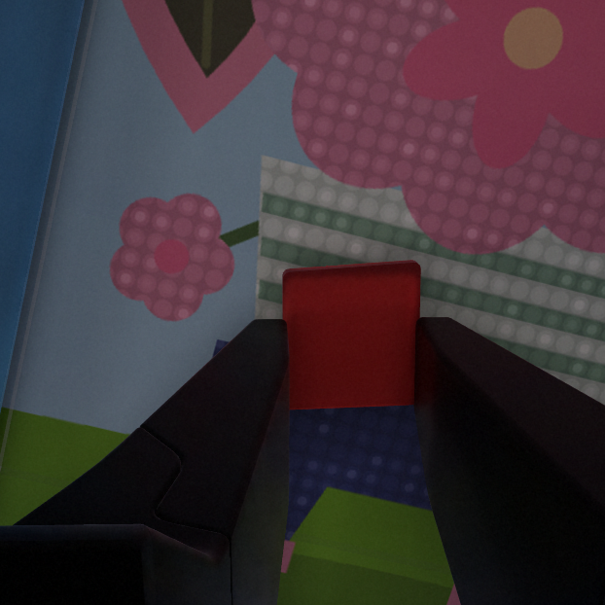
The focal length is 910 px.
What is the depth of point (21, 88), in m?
0.103
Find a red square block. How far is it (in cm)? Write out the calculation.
Pixel: (367, 347)
Edges: (350, 264), (356, 407)
Apparent size = sqrt((356 - 350)^2 + (407 - 264)^2) = 143 px
True size ≈ 1.8 cm
Depth = focal length * true size / apparent size = 910 * 1.8 / 143 = 11.5 cm
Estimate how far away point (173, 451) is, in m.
0.072
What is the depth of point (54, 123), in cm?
11.0
